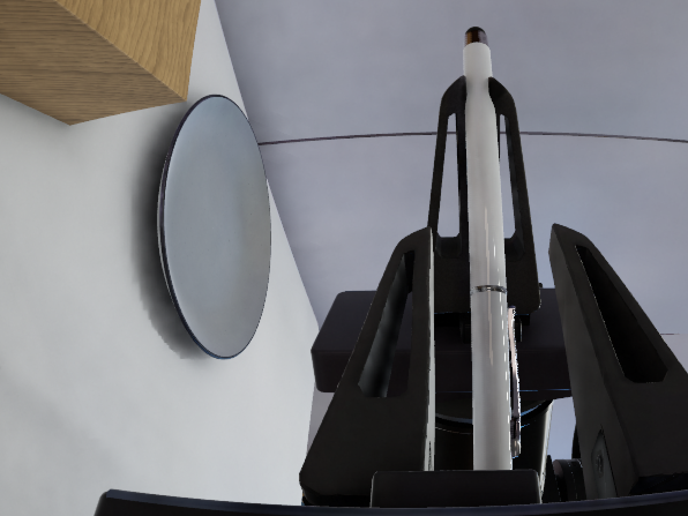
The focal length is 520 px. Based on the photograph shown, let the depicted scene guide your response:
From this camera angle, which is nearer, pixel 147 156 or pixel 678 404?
pixel 678 404

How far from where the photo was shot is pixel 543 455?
0.558ft

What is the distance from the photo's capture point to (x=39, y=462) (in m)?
0.23

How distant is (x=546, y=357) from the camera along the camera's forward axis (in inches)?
5.76

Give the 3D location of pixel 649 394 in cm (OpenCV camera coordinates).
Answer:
(4.5, 2.0, 6.6)

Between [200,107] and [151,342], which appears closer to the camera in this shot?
[151,342]

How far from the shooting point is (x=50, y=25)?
0.17 m

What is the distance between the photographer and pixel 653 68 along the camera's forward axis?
43.2 centimetres

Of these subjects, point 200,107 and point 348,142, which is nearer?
point 200,107

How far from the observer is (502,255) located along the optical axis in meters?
0.13

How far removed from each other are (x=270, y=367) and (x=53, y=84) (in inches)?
17.52

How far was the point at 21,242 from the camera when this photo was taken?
9.26 inches

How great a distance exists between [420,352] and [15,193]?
0.781 feet

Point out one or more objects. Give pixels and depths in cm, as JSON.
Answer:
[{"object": "white pen", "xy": [483, 247], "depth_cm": 12.6}, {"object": "gray plate", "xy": [226, 156], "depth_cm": 48.2}]

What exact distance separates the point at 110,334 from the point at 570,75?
0.46 metres

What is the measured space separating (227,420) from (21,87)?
0.35 metres

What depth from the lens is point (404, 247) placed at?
0.378ft

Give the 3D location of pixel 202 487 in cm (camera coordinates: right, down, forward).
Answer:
(-12.6, 18.9, 40.4)
